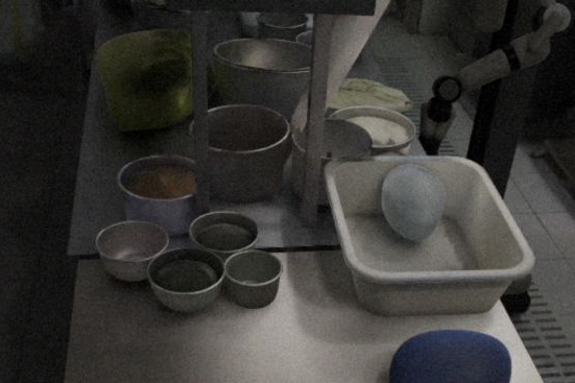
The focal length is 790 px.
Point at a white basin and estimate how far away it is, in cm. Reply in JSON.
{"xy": [423, 256], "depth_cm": 132.6}
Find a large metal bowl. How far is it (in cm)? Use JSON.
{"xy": [289, 50], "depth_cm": 177.8}
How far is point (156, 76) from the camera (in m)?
1.58
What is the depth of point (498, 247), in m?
1.26
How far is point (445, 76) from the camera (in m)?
1.86
